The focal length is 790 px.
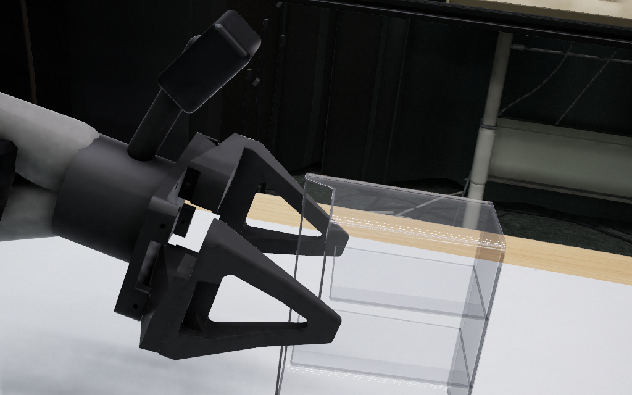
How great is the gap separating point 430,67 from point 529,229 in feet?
1.800

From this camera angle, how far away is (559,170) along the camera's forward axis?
190.7 cm

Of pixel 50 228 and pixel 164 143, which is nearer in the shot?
pixel 50 228

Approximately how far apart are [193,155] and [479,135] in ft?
5.030

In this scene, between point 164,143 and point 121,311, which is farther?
point 164,143

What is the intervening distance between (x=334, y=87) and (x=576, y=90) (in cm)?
68.5

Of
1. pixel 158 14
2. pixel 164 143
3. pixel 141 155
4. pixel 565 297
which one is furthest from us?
pixel 164 143

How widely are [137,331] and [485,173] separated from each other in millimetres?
1504

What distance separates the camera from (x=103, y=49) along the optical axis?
1.785 metres

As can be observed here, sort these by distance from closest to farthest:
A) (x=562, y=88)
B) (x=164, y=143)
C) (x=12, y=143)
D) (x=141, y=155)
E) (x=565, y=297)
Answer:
(x=12, y=143), (x=141, y=155), (x=565, y=297), (x=164, y=143), (x=562, y=88)

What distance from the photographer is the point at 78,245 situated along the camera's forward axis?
586mm

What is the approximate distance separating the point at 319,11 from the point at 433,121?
1.540 ft

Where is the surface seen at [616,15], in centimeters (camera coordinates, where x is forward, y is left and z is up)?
(133.6, -50.8, 30.7)

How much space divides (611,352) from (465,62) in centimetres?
185.0

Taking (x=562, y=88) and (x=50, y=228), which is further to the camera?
(x=562, y=88)

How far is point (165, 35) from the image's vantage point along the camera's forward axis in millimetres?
1744

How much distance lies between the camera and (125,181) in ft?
1.251

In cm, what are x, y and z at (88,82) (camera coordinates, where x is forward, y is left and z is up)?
(182.3, 52.5, 26.6)

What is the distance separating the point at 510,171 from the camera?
6.337ft

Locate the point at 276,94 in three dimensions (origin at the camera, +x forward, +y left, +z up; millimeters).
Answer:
(1925, 96, 250)

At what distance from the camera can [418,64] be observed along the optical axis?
229.6 cm

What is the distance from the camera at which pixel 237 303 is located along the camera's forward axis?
0.533m

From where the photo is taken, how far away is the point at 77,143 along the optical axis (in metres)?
0.383
